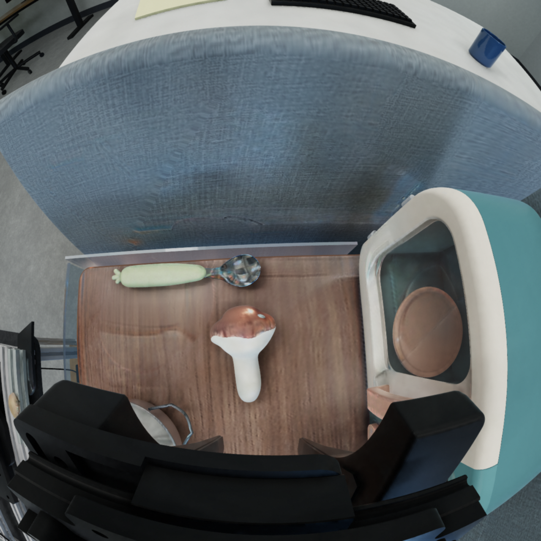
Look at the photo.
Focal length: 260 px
Input: Compute the norm of the vector from point <72, 51> to the blue mug at pixel <478, 57>. Report lengths in millimeters.
Output: 981
Input: Checking: how far is the green handled spoon at pixel <147, 276> from my camera right now? Report lengths in millimeters.
Output: 227
Input: camera to point <180, 313> distance pls
Report lengths in millimeters.
Output: 236
Input: depth check: point <45, 341> vs the blue mug at pixel <478, 57>, which is farther
Output: point <45, 341>
Input: How far is point <507, 314> from me, looking through this camera? Report lengths in millimeters.
Output: 89
Input: How far into the scene is point <200, 429>, counting from the camera? Report lengths in millimeters.
Output: 211
Input: How far is point <72, 51> from me, looking through this camera? Report lengths in millimeters.
Output: 311
